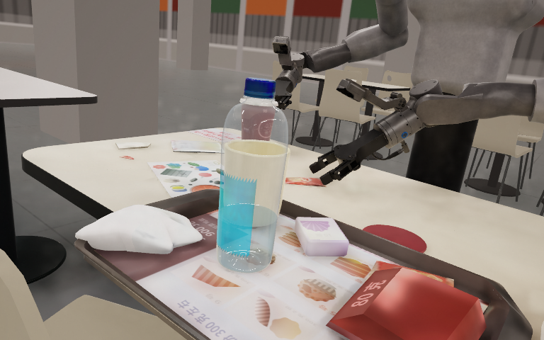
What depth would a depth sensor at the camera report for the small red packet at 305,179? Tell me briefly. Roughly 782 millimetres.
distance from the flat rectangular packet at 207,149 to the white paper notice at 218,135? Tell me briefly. It comes to 182 millimetres.
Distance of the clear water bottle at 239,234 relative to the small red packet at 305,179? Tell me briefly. Close to 384 millimetres.
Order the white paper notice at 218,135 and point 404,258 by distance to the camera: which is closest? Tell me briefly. Point 404,258.
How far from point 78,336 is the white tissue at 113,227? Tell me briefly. Estimated: 433 millimetres.
